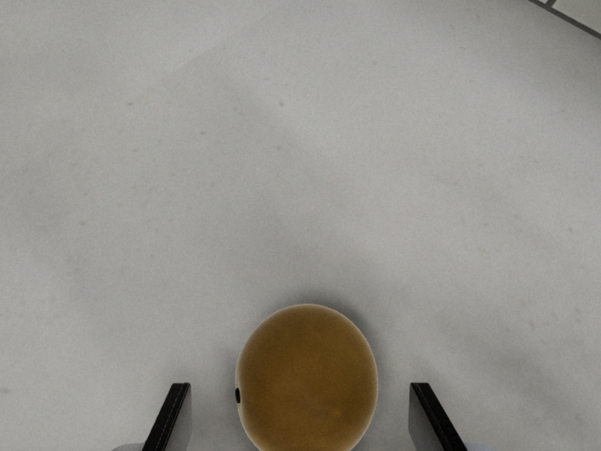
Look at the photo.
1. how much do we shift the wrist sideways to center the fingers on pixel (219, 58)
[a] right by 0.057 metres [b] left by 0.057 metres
b
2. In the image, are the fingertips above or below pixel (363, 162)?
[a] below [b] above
a
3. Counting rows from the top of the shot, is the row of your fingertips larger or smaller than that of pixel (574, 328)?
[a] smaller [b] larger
b
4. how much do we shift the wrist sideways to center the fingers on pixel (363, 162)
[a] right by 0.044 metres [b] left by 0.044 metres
a
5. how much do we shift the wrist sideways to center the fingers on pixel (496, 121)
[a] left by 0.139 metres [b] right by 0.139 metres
b
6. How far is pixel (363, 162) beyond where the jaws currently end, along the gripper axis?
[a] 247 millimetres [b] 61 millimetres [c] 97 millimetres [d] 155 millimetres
c
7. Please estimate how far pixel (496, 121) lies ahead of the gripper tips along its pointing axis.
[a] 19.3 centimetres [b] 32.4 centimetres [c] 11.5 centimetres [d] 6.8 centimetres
c
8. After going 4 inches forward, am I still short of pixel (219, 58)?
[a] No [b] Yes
b
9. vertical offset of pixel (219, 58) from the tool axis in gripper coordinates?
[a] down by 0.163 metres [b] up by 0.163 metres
b
